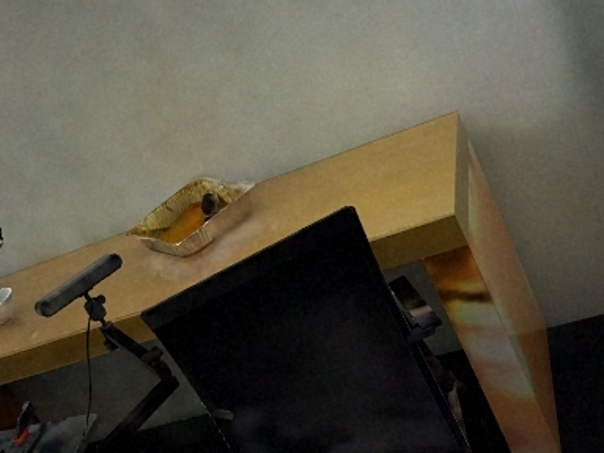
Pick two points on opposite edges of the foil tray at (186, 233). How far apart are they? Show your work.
True span ~ 29.7 cm
Edges: (152, 250), (242, 181)
Span in the image = sqrt((242 - 152)**2 + (250 - 181)**2) = 113 px
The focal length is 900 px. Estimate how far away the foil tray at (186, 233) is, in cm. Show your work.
Depth = focal length * true span / span in the image = 900 * 29.7 / 113 = 236.5 cm
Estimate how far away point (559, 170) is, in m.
2.28
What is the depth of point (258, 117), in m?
2.41
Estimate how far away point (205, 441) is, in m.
3.02
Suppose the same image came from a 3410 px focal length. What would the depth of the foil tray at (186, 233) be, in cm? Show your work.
Depth = focal length * true span / span in the image = 3410 * 29.7 / 113 = 896.3 cm
